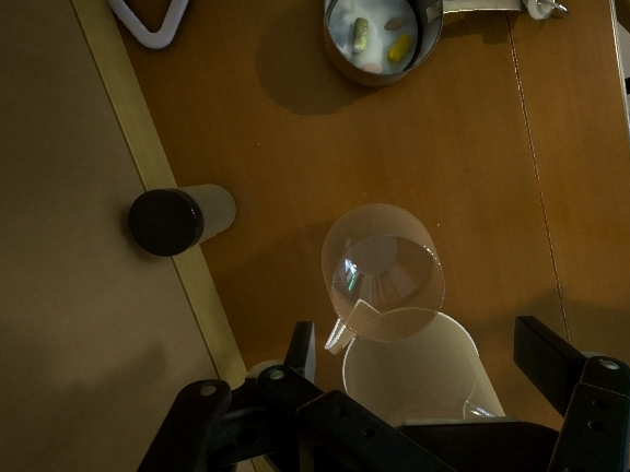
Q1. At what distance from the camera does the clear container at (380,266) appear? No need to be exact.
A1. From the lens, the clear container at (380,266) is about 31 cm away.

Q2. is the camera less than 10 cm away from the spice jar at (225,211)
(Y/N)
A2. N.

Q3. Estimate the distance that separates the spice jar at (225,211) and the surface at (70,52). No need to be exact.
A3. Taking depth into account, the spice jar at (225,211) and the surface at (70,52) are 14 cm apart.

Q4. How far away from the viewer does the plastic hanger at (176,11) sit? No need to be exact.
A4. The plastic hanger at (176,11) appears at a camera distance of 29 cm.

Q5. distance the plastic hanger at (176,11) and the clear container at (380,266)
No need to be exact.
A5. As the crow flies, the plastic hanger at (176,11) to the clear container at (380,266) is 26 cm.

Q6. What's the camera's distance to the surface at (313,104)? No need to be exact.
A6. The range from the camera to the surface at (313,104) is 30 cm.

